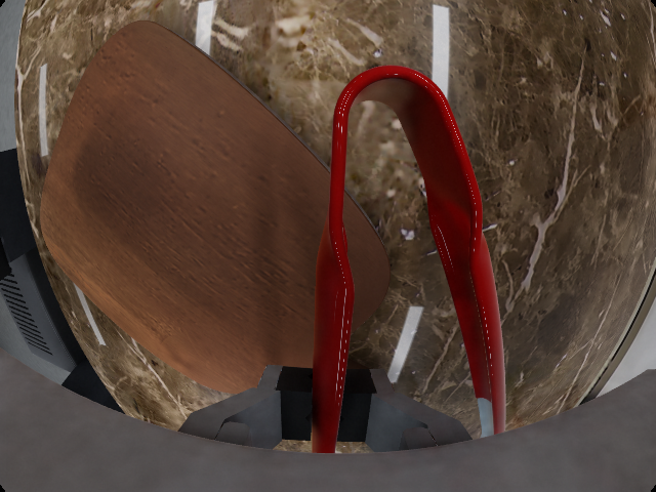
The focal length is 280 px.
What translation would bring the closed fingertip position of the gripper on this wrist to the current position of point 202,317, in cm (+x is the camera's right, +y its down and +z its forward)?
(-8.5, 0.3, 9.0)

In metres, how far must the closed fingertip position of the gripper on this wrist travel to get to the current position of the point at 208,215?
0.109

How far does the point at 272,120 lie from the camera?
126 mm

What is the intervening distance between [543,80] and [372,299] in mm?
187

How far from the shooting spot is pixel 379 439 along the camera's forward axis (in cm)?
6.0

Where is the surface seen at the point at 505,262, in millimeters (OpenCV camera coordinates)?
(128, 12, 173)

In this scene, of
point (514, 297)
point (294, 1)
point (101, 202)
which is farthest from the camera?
point (514, 297)

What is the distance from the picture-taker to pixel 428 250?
0.171 meters

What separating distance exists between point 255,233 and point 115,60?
143 mm

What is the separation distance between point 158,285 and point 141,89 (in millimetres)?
126

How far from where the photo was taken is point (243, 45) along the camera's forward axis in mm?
123

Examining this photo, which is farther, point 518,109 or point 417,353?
point 417,353

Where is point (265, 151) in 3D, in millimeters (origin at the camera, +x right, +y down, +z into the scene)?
(-31, -47, 132)

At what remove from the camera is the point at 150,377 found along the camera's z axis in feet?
0.769

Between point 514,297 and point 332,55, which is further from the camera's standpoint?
point 514,297

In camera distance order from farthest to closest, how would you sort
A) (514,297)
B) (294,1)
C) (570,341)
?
(570,341) > (514,297) > (294,1)

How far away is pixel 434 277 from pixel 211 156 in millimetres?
156

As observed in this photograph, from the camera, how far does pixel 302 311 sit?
0.169 meters

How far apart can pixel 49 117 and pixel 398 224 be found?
289 millimetres

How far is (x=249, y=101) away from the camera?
0.399 ft

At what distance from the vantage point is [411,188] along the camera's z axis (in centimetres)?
15.5

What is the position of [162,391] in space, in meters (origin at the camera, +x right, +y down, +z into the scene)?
(-0.183, 0.161, 0.243)

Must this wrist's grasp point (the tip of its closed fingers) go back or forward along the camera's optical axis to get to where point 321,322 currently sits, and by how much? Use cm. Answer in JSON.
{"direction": "back", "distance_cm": 3.1}

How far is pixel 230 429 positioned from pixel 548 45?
248mm

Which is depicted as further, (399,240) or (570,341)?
(570,341)

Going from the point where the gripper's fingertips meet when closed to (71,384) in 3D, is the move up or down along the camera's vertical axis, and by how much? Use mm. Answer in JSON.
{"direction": "down", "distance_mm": 237}

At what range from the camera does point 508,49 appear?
0.382ft
